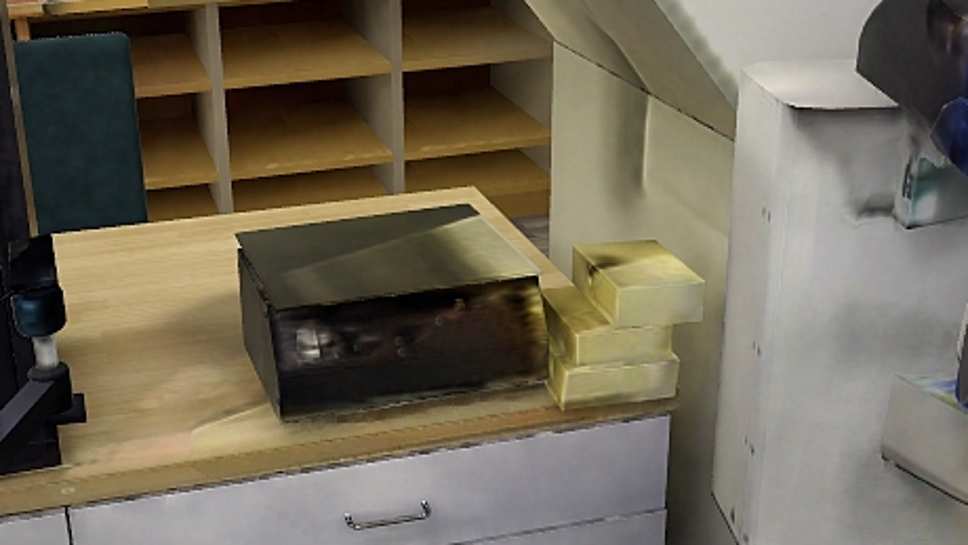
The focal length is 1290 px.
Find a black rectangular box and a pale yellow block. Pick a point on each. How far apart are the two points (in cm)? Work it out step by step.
Black rectangular box: pixel (363, 259), depth: about 165.0 cm
Pale yellow block: pixel (577, 341), depth: about 160.2 cm
Offset in the image plane: about 28.5 cm
Depth offset = 165.0 - 160.2 = 4.8 cm
Straight-line distance = sqrt(offset in the image plane^2 + depth offset^2) = sqrt(28.5^2 + 4.8^2) = 28.9 cm
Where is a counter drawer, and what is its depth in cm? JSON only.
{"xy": [621, 455], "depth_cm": 168.5}
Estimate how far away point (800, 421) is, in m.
1.345
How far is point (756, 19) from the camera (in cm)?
153.3
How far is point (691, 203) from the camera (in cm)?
182.4
